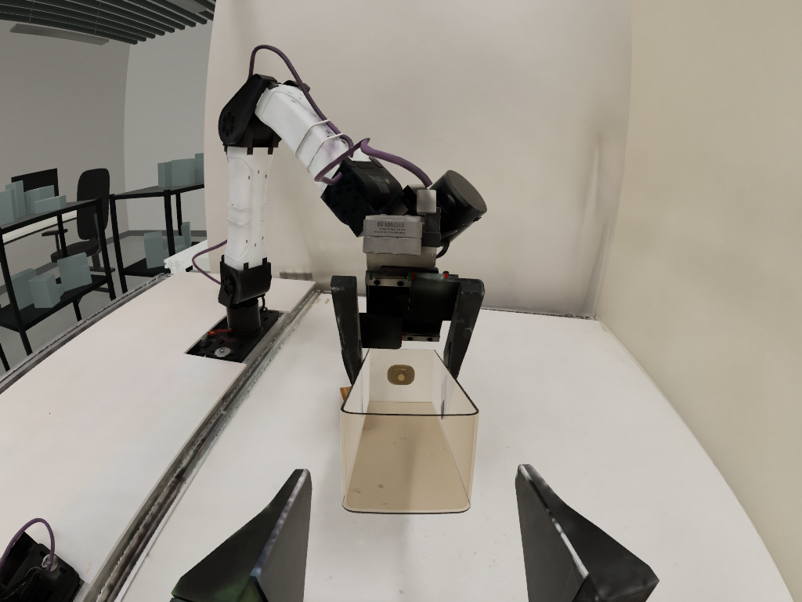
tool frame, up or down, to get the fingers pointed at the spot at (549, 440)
down

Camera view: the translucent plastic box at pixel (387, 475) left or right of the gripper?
left

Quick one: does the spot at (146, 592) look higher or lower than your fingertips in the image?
lower

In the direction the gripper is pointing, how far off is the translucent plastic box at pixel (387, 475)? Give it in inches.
approx. 1.2 inches

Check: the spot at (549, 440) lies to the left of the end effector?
no

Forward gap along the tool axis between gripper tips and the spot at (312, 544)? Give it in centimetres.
approx. 11.0 centimetres

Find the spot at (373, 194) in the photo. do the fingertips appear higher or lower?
lower

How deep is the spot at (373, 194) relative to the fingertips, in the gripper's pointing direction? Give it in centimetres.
approx. 25.1 centimetres

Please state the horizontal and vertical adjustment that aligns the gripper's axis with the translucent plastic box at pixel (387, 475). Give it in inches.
left: 0.5 inches / down: 0.5 inches

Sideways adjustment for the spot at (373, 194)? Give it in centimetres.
left: 3.4 centimetres

